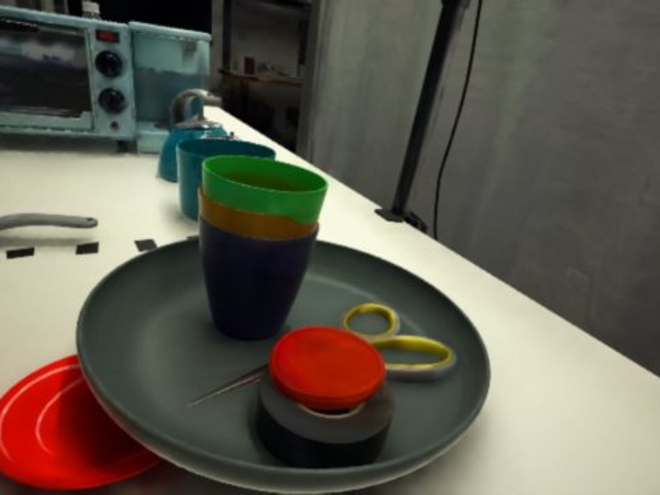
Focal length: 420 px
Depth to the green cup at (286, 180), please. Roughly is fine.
0.30 m
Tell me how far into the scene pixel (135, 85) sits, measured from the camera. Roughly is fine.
0.79 m
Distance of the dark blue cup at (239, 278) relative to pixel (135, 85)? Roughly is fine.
0.69 m
